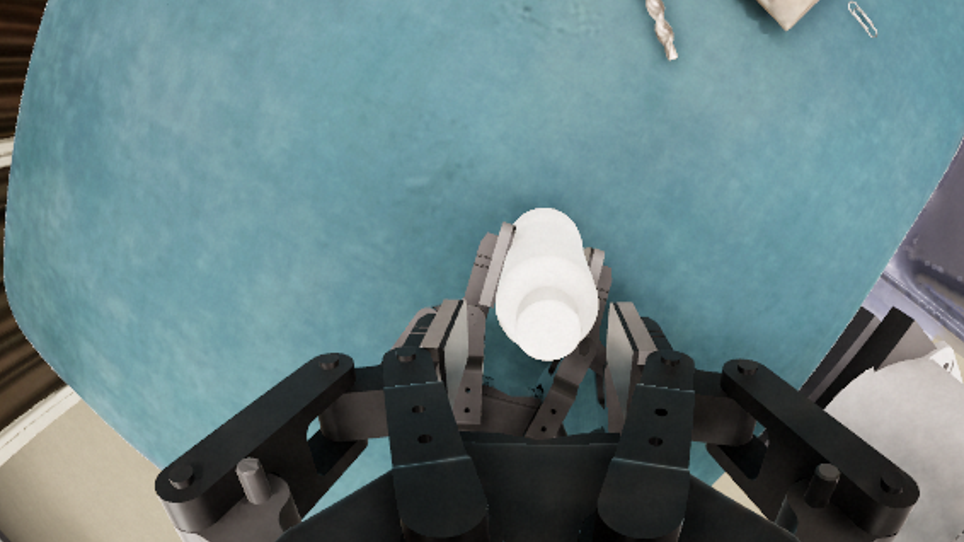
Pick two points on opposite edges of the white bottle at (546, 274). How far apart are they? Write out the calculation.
Real size ≈ 3.1 cm
Opposite edges: (500, 277), (590, 272)
Size in pixels = √((590 − 500)² + (277 − 272)²) = 90 px
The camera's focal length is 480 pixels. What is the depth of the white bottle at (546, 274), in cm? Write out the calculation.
Distance = focal length × real size / size in pixels = 480 × 3.1 / 90 = 16.5 cm
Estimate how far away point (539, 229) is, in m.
0.205
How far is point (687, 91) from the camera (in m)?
0.248
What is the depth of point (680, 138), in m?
0.255
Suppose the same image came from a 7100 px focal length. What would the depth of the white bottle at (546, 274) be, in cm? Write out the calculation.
Distance = focal length × real size / size in pixels = 7100 × 3.1 / 90 = 244.6 cm
